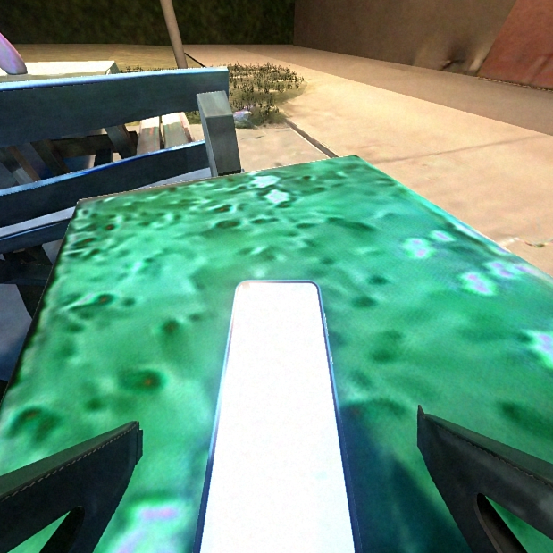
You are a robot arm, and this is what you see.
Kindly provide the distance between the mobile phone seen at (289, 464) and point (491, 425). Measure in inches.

5.2 inches

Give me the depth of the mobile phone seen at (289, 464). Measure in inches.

4.6 inches

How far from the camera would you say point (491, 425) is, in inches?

5.2 inches

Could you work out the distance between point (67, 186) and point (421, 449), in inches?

24.3 inches

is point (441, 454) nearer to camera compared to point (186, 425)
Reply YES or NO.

YES

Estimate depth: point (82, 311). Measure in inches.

7.3 inches

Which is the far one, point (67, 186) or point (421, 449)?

point (67, 186)

